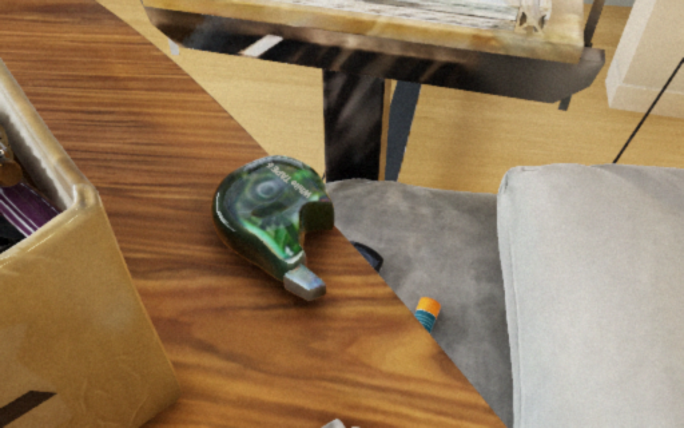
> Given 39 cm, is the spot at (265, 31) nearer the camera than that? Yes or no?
No.
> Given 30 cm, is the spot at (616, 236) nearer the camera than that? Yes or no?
No.
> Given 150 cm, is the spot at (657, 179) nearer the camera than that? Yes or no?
Yes.
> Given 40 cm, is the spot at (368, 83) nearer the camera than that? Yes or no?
No.
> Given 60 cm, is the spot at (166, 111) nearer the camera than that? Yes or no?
Yes.
